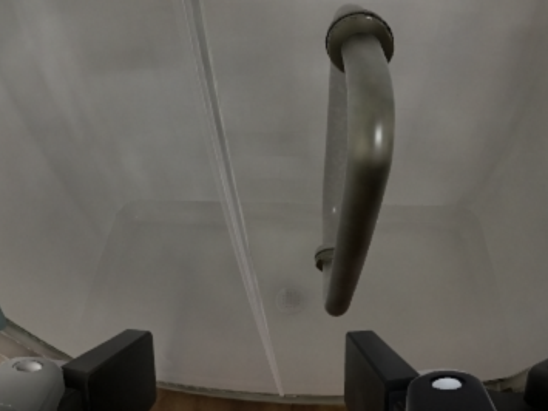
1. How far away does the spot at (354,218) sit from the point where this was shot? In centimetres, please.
15.9 cm
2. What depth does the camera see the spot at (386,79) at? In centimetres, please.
12.7 cm
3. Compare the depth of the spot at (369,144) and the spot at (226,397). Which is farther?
The spot at (226,397)
